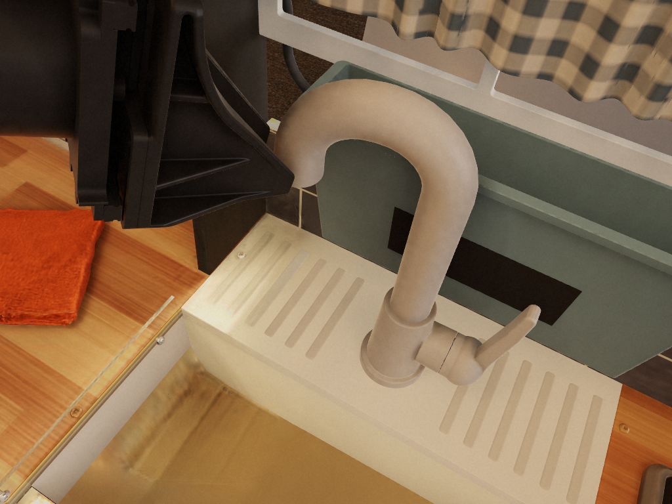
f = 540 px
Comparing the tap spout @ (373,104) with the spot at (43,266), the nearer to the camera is the tap spout @ (373,104).
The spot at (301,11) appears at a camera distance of 173.1 cm.
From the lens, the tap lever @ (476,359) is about 34.3 cm away.
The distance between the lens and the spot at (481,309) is 37.3 cm.
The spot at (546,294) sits 32.1 cm from the camera.
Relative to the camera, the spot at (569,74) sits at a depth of 25.6 cm.
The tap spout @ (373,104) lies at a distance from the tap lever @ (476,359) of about 18.8 cm.
